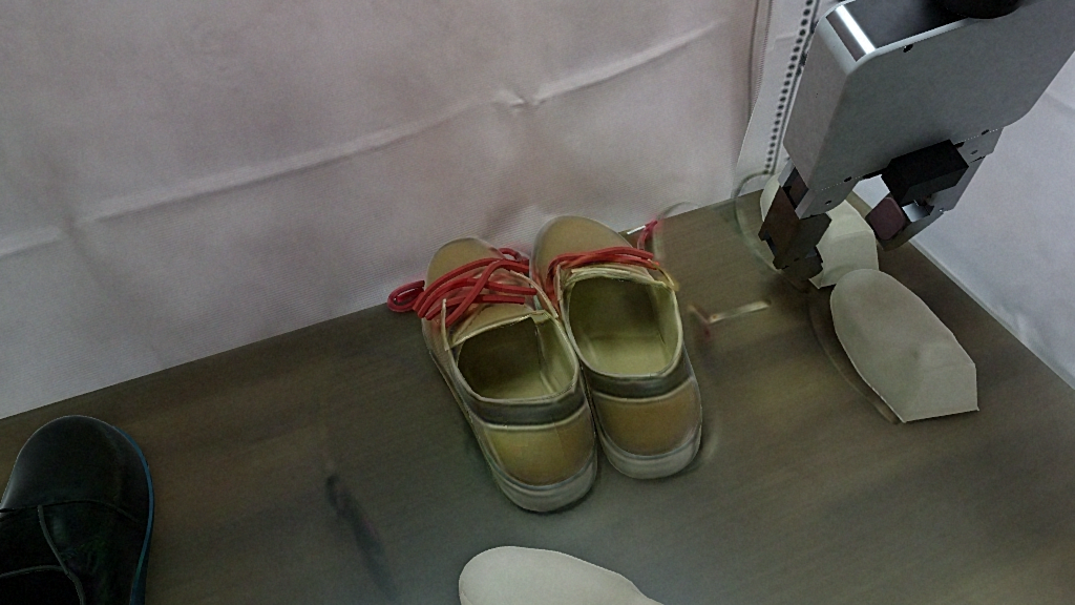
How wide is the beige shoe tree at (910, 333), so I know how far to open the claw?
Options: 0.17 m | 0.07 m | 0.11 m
0.07 m

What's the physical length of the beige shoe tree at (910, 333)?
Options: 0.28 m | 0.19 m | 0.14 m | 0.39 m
0.14 m

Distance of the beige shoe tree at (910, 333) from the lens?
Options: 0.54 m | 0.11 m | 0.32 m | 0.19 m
0.54 m

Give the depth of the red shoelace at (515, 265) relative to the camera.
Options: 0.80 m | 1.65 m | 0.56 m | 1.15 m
0.56 m

